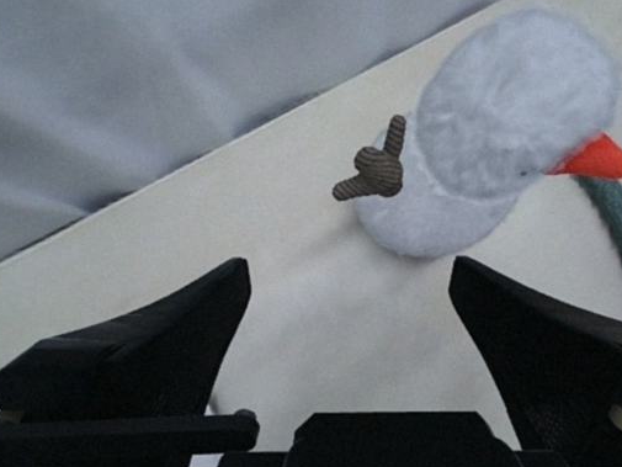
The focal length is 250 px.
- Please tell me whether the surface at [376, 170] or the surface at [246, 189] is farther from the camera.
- the surface at [246, 189]
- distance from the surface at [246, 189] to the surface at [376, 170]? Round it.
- 8 inches
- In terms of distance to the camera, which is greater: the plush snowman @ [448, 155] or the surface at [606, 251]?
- the surface at [606, 251]
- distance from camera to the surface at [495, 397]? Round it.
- 9 inches
